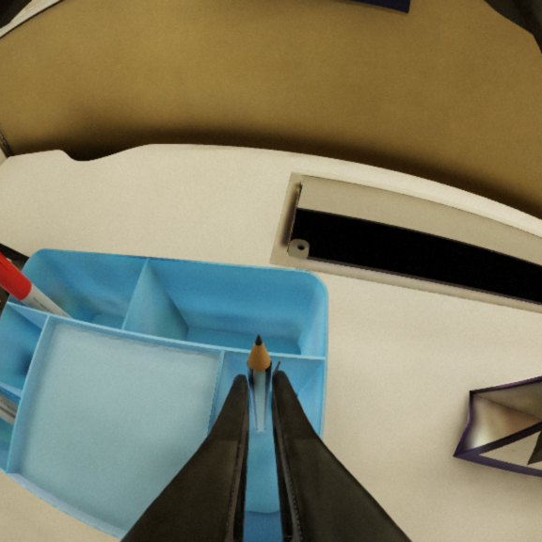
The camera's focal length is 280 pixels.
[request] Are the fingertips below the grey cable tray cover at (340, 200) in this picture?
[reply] yes
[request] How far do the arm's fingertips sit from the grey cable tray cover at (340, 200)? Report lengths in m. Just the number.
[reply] 0.217
